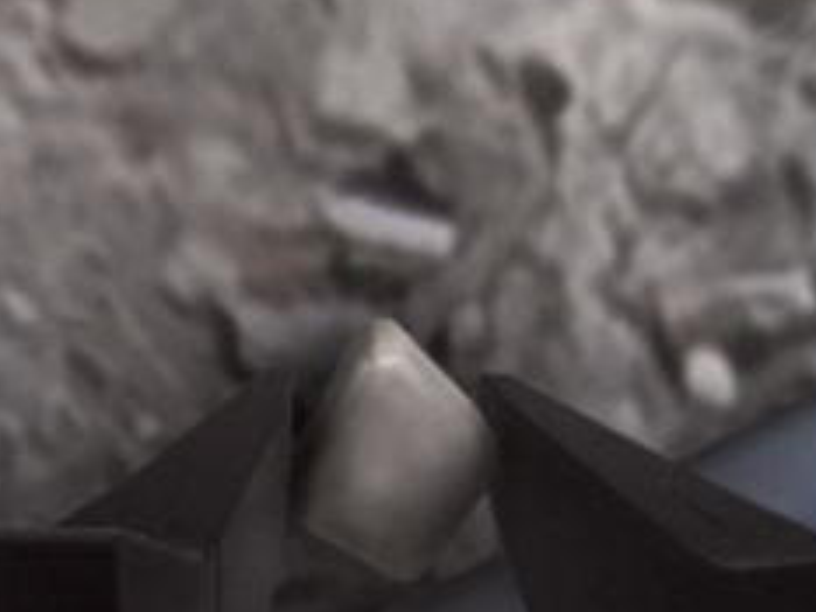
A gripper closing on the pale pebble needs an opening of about 0.025 m.
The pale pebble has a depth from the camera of 0.096 m.
